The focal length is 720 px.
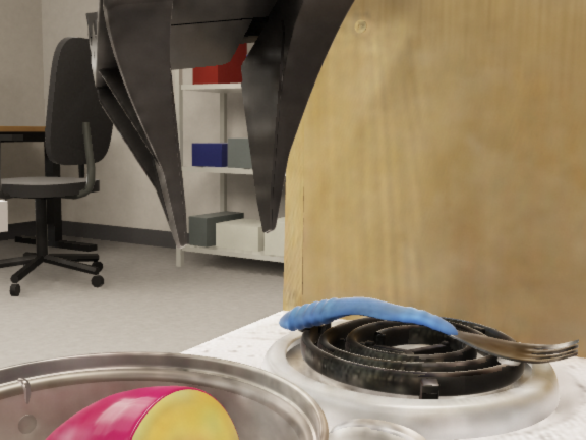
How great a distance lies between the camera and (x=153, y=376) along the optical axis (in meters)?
0.201

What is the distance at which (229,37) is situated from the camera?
296mm

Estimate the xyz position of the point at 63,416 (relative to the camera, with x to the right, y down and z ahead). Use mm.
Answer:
(-63, 54, 196)

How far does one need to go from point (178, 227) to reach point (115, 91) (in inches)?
2.37

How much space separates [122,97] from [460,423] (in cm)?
18.2

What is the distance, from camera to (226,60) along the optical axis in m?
0.324

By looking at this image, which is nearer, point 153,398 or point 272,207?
point 153,398

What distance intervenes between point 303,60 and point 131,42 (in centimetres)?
6.6

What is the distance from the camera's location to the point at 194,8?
26.1 cm

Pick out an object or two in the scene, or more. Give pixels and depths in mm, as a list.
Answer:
- blue fork (365, 306): 323 mm

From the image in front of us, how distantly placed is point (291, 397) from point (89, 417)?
2.07 inches

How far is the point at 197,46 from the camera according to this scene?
0.982 ft

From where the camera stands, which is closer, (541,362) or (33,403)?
(33,403)

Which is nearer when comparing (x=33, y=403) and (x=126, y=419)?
(x=126, y=419)

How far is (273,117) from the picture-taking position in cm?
28.6

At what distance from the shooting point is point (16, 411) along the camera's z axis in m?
0.189

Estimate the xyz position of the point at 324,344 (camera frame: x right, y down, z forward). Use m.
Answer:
(0.014, 0.056, 0.323)

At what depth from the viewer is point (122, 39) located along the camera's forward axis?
0.767 ft
